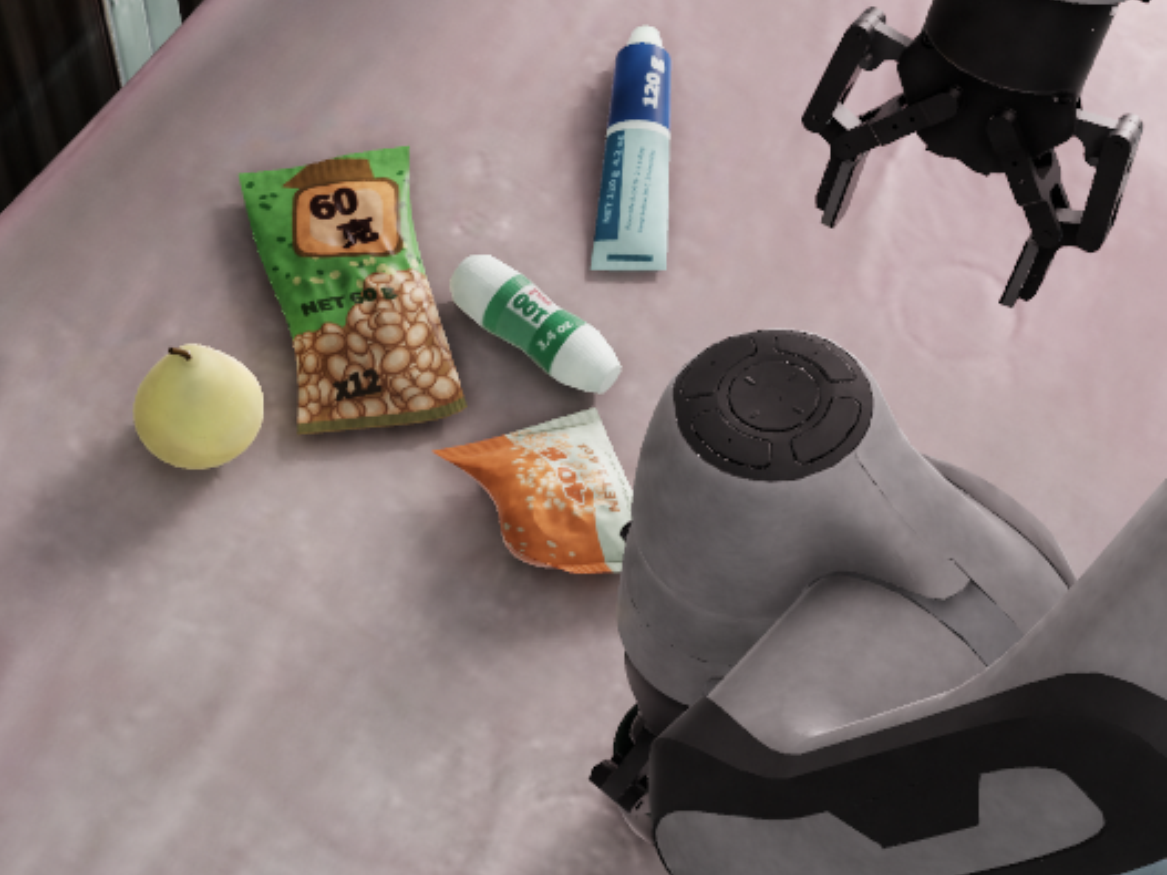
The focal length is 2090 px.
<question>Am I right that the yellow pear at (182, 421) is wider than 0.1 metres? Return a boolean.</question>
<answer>False</answer>
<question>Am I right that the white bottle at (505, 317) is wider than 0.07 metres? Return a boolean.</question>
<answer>False</answer>
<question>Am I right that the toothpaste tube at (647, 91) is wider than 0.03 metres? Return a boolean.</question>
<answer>True</answer>
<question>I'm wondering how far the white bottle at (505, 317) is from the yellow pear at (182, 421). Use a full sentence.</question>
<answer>distance from the yellow pear at (182, 421) to the white bottle at (505, 317) is roughly 0.20 metres</answer>
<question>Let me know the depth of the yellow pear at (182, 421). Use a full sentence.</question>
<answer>Seen from the camera, the yellow pear at (182, 421) lies at a depth of 1.17 metres.</answer>
